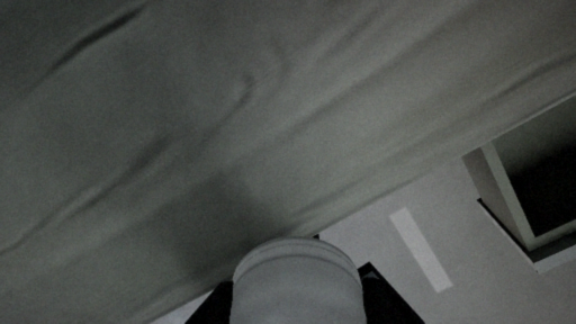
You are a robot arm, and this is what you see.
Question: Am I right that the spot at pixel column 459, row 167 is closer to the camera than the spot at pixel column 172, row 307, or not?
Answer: No

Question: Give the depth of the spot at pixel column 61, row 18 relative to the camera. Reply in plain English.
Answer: Looking through the camera, the spot at pixel column 61, row 18 is about 0.248 meters away.

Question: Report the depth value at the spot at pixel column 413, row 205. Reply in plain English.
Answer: The spot at pixel column 413, row 205 lies at roughly 1.113 meters from the camera.

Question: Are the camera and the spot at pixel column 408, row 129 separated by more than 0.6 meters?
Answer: No

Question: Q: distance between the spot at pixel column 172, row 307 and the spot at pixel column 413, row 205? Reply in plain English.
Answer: The direct distance between the spot at pixel column 172, row 307 and the spot at pixel column 413, row 205 works out to 0.896 meters.

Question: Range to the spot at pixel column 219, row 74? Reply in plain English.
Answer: In this image, the depth of the spot at pixel column 219, row 74 is roughly 0.260 meters.

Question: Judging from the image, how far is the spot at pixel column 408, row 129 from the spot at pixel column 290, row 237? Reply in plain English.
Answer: The straight-line distance between the spot at pixel column 408, row 129 and the spot at pixel column 290, row 237 is 0.202 meters.

